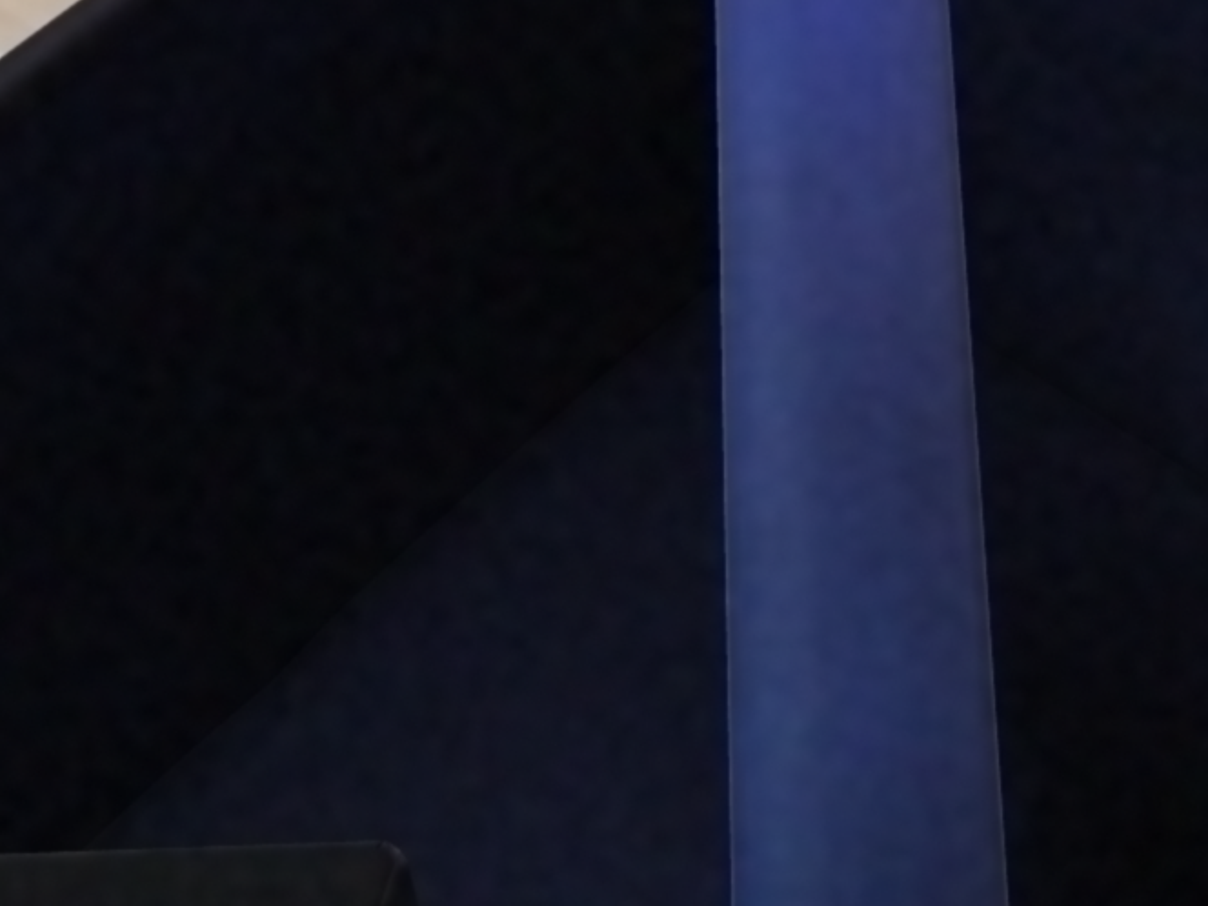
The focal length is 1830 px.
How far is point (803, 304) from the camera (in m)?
0.14
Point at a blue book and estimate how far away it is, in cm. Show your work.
Position in the image: (808, 208)
Edges: (724, 503), (980, 498)
Span in pixels = sqrt((980 - 724)**2 + (503 - 498)**2) = 256 px
Physical span ~ 1.9 cm
Depth = focal length * physical span / span in pixels = 1830 * 1.9 / 256 = 13.6 cm
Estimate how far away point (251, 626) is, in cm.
35.0
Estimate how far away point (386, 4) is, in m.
0.26
